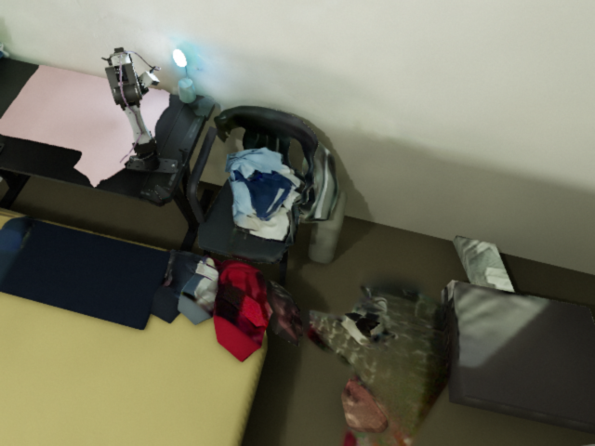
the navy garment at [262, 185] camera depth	2.15 m
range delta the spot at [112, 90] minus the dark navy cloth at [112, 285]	-0.39 m
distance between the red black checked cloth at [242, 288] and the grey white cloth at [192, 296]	0.21 m
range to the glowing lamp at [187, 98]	2.06 m
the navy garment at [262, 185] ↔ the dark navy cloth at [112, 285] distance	0.79 m
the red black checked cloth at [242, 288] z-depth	1.93 m
